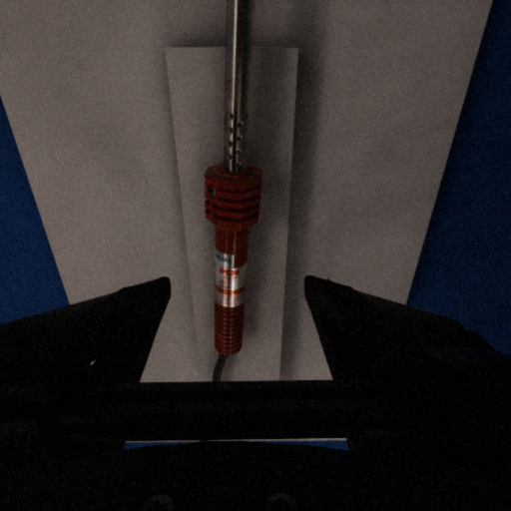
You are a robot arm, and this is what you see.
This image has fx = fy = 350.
To aim the arm at point [435, 164], jog it 4.1 in to the right and 1.6 in up.
Of point [235, 89] and point [237, 190], the one the claw is nearest to is point [237, 190].
